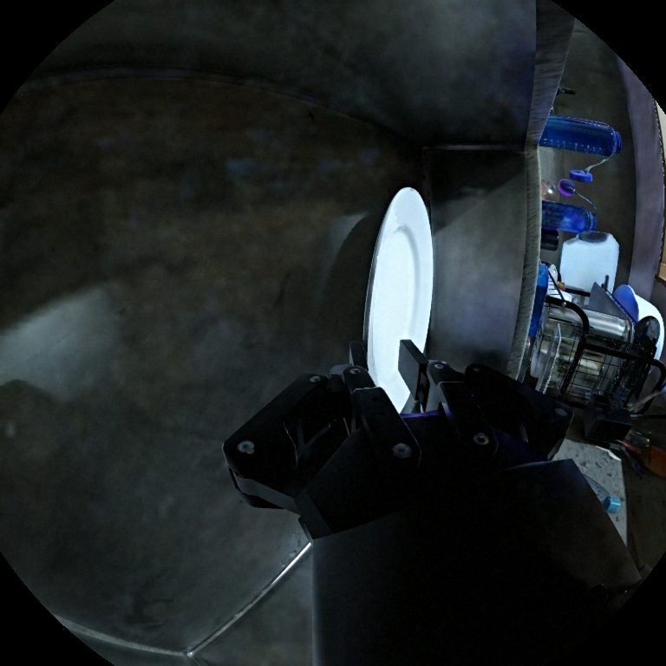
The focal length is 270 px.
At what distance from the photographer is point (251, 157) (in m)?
0.115

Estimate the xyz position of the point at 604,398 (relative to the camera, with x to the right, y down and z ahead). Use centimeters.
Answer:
(58.1, 14.0, 36.7)

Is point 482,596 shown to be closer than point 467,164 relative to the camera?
Yes

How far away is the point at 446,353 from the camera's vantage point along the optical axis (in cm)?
41.2

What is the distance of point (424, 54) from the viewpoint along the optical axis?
7.6 centimetres

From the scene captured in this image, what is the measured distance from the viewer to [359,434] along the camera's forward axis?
0.291ft

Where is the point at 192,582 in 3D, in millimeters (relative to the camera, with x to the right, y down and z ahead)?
(-100, 176, 118)

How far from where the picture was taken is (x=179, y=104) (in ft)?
0.248

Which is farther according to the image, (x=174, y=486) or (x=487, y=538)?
(x=174, y=486)

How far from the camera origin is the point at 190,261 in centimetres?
10.5

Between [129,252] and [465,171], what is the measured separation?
1.185 ft

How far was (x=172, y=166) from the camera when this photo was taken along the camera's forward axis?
8.5 centimetres

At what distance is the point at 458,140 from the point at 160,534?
0.434 metres

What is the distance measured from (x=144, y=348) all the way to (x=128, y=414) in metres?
0.030

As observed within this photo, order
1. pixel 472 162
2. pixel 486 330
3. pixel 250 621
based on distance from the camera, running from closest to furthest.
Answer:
1. pixel 250 621
2. pixel 472 162
3. pixel 486 330

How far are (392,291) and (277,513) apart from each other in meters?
0.216

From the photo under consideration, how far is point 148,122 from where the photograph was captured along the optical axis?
0.226 feet

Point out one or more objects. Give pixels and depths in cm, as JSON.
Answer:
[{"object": "blue water bottle", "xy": [564, 131], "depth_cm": 34.5}, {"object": "cutlery caddy", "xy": [597, 421], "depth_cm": 33.8}, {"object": "red spatula", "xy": [619, 441], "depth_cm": 30.7}, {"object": "black dish rack", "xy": [609, 376], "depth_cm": 38.6}]
